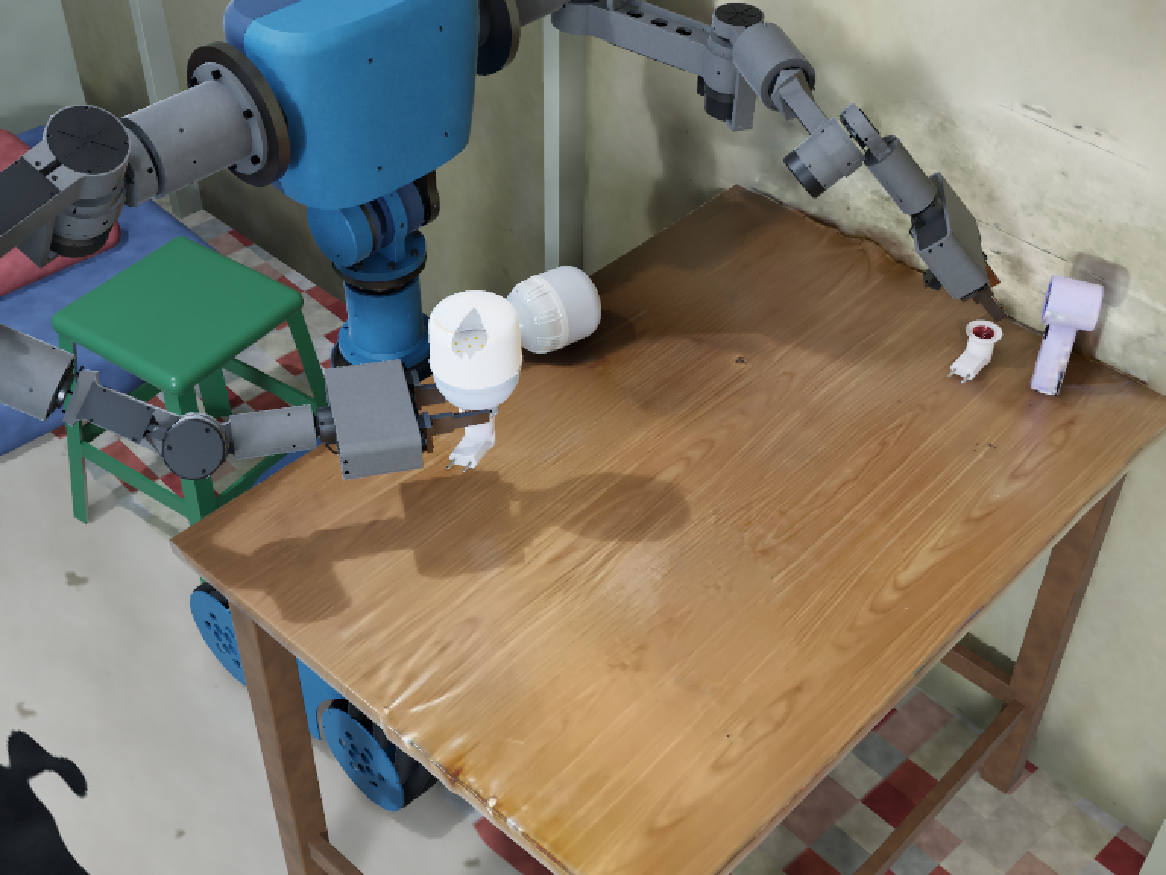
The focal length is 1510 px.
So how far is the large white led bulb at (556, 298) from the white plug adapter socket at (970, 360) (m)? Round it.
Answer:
0.5
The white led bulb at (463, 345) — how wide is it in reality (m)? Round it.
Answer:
0.1
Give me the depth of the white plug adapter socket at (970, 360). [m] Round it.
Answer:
1.9
